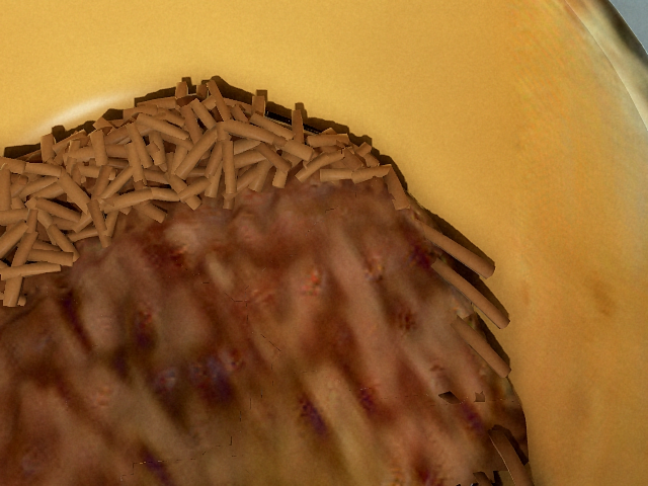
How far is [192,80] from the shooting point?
0.22 metres

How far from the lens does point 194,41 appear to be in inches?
8.50

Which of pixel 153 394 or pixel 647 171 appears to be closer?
pixel 647 171

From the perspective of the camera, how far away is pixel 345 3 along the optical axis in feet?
0.64

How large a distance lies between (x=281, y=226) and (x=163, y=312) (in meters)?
0.03

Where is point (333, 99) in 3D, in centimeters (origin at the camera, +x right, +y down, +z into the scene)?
(0.2, -3.6, 21.5)

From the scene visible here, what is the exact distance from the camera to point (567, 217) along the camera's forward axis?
17.0cm

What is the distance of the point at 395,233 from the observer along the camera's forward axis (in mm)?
199

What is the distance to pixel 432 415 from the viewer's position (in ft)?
0.62

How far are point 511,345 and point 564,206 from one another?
38mm

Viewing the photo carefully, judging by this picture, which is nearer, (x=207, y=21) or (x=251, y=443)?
(x=251, y=443)

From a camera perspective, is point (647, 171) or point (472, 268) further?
point (472, 268)

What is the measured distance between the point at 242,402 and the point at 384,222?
0.05 meters

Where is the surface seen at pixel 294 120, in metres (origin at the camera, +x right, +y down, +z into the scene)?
(-0.007, -0.030, 0.208)

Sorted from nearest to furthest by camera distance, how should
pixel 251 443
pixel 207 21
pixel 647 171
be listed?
pixel 647 171 → pixel 251 443 → pixel 207 21

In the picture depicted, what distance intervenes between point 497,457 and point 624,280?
5.1 centimetres

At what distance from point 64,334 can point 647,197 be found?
132 mm

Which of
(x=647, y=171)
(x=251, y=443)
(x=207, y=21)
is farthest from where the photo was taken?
(x=207, y=21)

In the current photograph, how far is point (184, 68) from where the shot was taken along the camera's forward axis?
8.69 inches

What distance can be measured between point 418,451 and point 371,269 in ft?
0.14

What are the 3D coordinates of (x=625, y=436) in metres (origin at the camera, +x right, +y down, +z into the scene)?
(0.054, 0.034, 0.151)

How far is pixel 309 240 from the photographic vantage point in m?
0.20

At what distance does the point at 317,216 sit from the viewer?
7.94 inches
